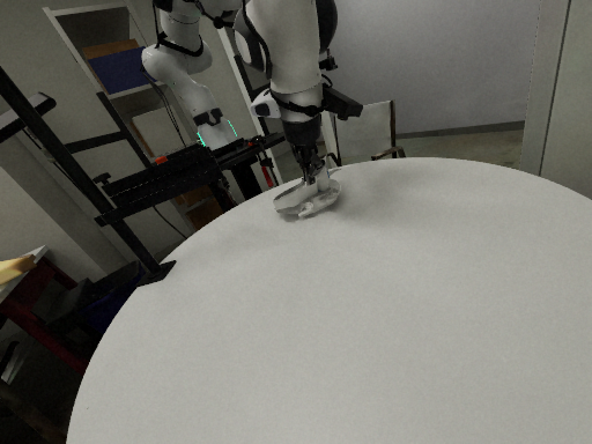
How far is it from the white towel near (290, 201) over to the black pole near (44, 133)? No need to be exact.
Around 50 cm
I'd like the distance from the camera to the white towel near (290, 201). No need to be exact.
Around 59 cm
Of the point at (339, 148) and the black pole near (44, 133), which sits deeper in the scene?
The point at (339, 148)
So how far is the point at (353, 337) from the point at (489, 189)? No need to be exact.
Around 40 cm
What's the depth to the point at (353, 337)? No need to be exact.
Around 28 cm
